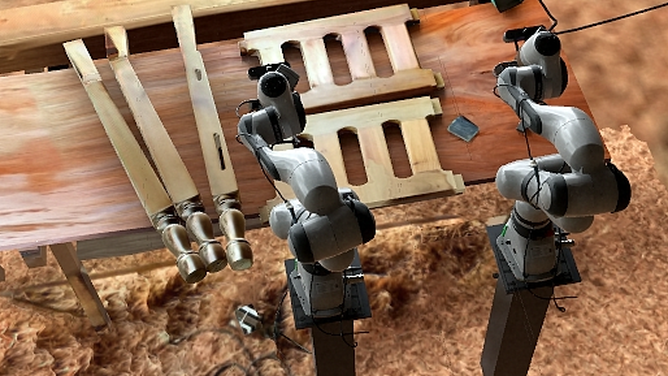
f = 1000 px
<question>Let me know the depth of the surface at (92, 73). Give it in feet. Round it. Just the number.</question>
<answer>11</answer>
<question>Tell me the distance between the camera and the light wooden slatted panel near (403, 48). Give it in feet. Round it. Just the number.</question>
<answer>12</answer>
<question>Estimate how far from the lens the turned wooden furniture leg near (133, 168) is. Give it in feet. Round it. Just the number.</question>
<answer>11</answer>
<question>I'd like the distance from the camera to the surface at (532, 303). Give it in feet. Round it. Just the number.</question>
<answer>11</answer>
